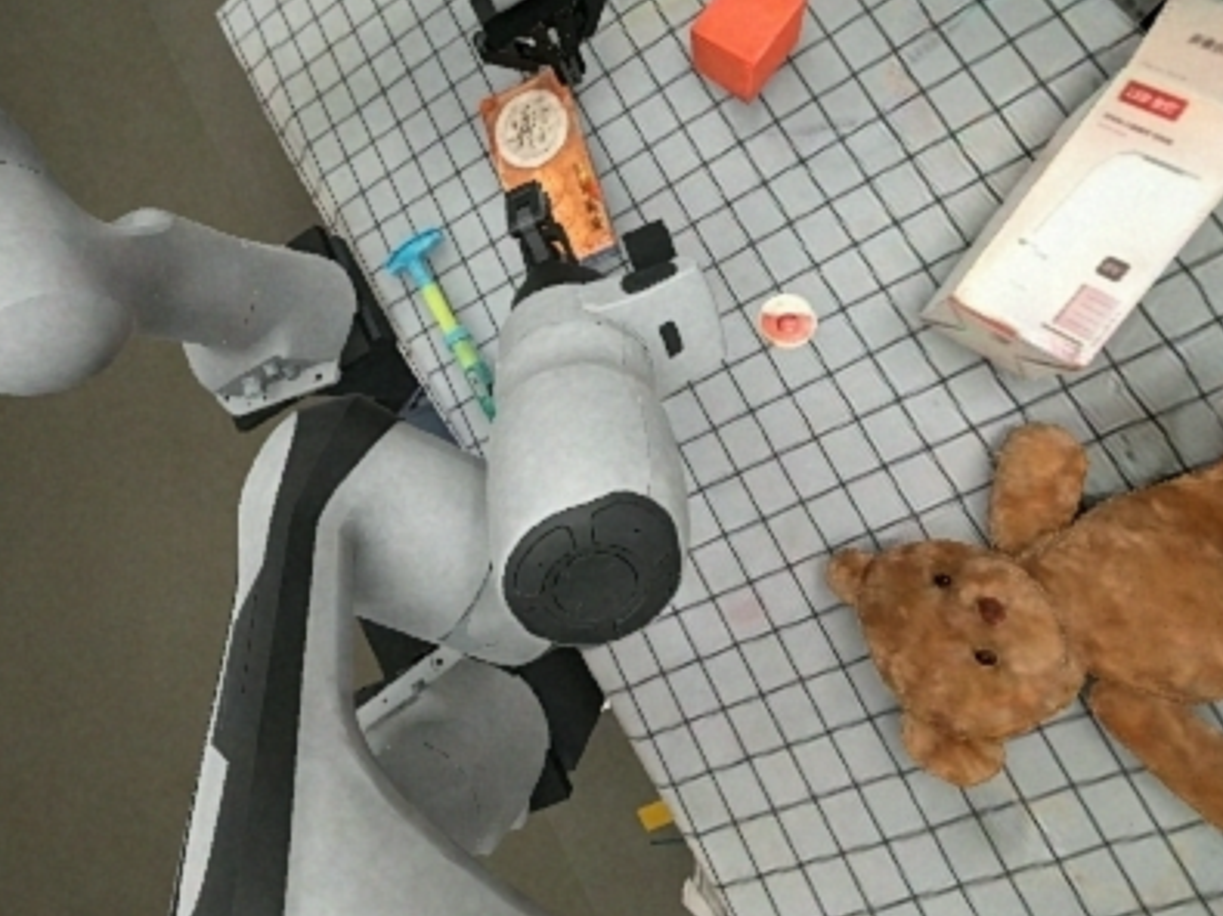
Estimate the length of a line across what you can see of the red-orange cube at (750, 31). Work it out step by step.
Physical size ≈ 8.8 cm
Edge pixels: (712, 2), (786, 58)
Size in pixels = √((786 - 712)² + (58 - 2)²) = 93 px
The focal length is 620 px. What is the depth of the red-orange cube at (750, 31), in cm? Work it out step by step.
Distance from the camera = focal length × physical size / size in pixels = 620 × 8.8 / 93 = 58.7 cm
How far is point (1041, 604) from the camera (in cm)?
43.1
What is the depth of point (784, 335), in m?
0.580
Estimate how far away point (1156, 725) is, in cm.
45.4
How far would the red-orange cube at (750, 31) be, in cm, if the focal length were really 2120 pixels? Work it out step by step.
Distance from the camera = focal length × physical size / size in pixels = 2120 × 8.8 / 93 = 200.6 cm
